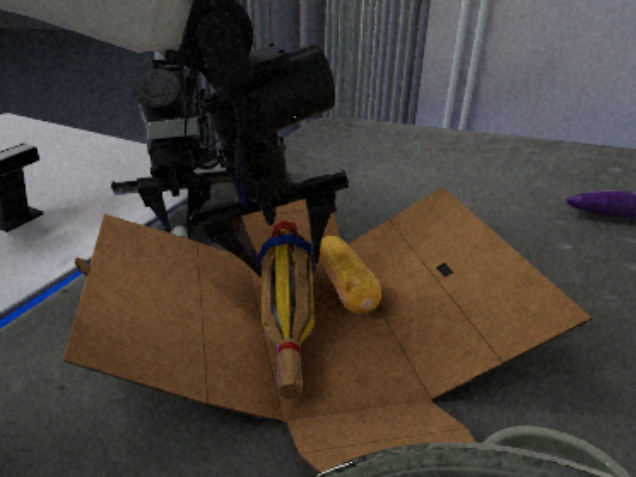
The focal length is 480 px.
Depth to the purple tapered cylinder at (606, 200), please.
Its depth is about 68.7 centimetres.
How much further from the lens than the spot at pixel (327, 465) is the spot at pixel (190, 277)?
18.2 centimetres.
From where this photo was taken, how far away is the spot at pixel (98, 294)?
The camera is 39.2 centimetres from the spot at pixel (98, 294).
